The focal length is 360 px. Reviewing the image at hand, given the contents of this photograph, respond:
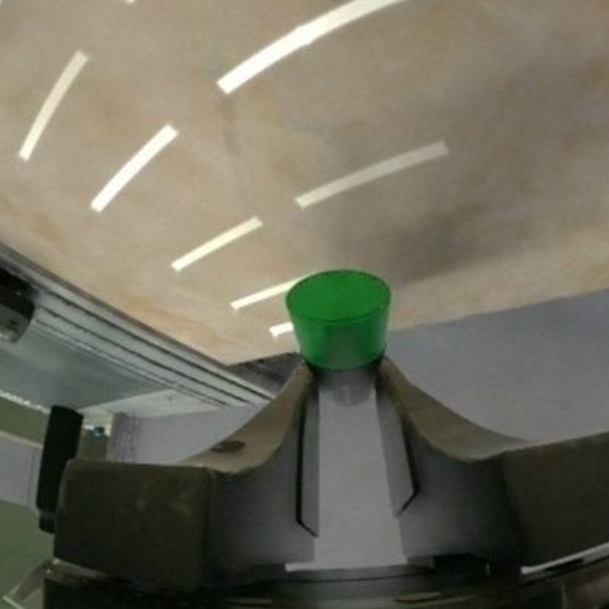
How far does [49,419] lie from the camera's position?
469 mm

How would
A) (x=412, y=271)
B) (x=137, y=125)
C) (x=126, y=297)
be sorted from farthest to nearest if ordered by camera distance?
(x=126, y=297), (x=412, y=271), (x=137, y=125)

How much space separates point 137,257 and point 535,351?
252 mm

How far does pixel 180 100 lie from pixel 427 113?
68mm

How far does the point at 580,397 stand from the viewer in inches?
6.98

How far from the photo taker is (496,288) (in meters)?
0.148

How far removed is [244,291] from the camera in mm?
172

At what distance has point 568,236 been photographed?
0.111 m

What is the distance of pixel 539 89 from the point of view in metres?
0.069

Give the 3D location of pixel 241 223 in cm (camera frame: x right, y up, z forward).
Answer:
(-2.4, 3.1, 13.1)

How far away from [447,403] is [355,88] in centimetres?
21.8

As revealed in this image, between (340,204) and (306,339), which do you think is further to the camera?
(340,204)

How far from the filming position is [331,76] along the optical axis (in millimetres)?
80

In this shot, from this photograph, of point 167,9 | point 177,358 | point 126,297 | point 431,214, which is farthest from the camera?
point 177,358

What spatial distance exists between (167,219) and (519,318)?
0.777ft

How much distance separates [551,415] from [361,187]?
0.194 meters

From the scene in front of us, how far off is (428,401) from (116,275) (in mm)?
157

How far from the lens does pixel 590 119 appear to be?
0.070 m

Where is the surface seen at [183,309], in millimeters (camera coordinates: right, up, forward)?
(-68, -2, 192)

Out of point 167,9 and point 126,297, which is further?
point 126,297

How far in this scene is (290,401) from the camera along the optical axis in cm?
9.7

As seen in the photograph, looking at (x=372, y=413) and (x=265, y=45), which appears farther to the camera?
(x=372, y=413)

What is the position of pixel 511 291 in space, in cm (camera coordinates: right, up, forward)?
(9.7, 0.8, 14.8)
